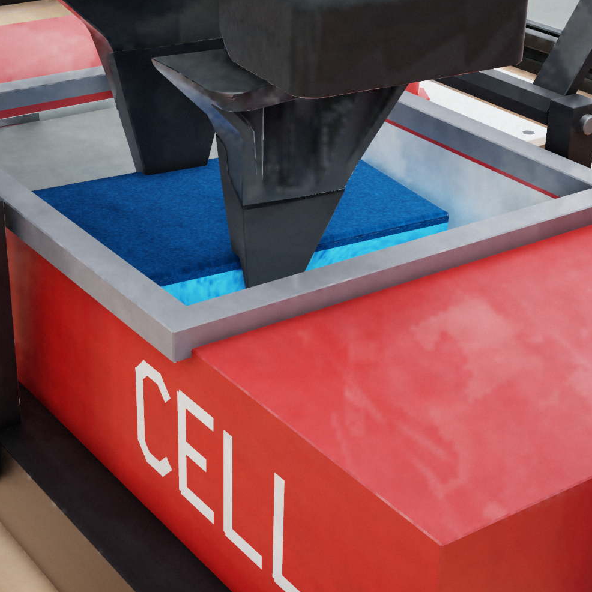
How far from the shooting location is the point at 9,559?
0.315 meters

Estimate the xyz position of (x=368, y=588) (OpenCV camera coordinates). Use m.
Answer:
(0.012, 0.049, 0.223)

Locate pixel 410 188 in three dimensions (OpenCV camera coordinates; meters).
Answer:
(0.033, -0.031, 0.381)

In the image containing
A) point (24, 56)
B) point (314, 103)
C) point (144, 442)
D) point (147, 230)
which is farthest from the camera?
point (24, 56)

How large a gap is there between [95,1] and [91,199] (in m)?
0.052

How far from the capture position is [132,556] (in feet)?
0.903

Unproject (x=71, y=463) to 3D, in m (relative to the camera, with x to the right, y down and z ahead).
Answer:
(-0.052, 0.039, 0.305)

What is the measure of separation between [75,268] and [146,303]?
0.027 meters

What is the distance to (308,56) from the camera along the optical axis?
239 mm

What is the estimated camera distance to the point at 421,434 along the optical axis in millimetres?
230

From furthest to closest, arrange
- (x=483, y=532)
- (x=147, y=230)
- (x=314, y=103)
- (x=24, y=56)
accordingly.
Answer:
(x=24, y=56), (x=147, y=230), (x=314, y=103), (x=483, y=532)

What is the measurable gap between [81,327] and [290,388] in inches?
2.82

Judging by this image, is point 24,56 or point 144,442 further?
point 24,56

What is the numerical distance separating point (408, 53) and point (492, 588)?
0.100m

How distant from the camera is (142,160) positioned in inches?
14.42

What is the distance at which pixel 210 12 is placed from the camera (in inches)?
14.31

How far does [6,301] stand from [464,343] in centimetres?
10.9

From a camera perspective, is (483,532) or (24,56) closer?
(483,532)

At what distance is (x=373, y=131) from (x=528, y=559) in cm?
12.7

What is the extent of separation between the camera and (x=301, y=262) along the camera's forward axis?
0.330m

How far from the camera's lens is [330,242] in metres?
0.336

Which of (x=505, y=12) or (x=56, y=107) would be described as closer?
(x=505, y=12)

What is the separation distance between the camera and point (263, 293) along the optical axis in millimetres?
265
